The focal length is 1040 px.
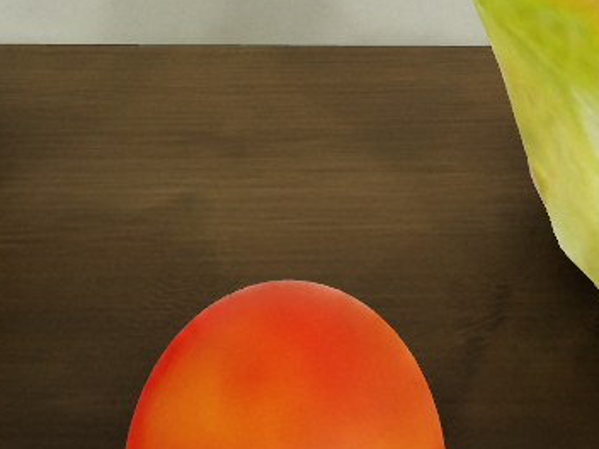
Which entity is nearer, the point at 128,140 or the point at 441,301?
the point at 441,301

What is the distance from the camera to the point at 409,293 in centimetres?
24.4

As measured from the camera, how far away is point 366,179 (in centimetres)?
27.5

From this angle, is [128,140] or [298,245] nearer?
[298,245]

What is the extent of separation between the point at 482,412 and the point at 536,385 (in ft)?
0.047

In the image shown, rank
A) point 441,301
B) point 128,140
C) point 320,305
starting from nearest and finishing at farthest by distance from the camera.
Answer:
point 320,305
point 441,301
point 128,140

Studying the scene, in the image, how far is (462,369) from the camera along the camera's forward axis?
22.8cm

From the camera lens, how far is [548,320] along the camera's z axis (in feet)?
0.778

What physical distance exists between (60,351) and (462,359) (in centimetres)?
8.9

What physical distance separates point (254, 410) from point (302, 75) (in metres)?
0.174

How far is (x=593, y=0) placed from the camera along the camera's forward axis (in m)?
0.199

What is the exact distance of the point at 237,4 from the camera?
1.448 ft

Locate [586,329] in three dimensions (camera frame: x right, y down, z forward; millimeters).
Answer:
(65, 24, 235)

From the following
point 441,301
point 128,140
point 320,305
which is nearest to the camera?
point 320,305

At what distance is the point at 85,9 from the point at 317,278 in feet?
0.800

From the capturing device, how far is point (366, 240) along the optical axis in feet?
0.846

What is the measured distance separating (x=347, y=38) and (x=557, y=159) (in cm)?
23.9

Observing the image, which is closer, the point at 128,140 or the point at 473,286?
the point at 473,286

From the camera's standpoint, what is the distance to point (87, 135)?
29.1 cm

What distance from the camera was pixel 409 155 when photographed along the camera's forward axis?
0.923 feet

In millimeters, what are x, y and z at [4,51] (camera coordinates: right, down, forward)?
(-91, -54, 323)

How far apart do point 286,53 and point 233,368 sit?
179 millimetres

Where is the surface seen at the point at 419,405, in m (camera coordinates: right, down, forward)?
(0.019, 0.029, 0.165)
